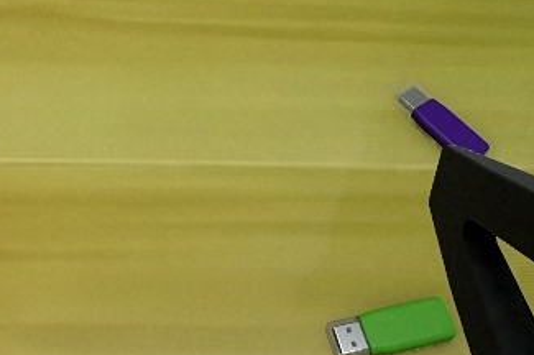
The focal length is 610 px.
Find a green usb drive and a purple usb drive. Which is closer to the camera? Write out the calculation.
Green usb drive: pixel (423, 324), depth: about 25.8 cm
Purple usb drive: pixel (437, 122), depth: about 32.1 cm
Compare the depths: 25.8 < 32.1
Closer: green usb drive
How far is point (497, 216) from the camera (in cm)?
9.3
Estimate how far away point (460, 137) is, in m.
0.316
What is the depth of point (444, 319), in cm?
25.9
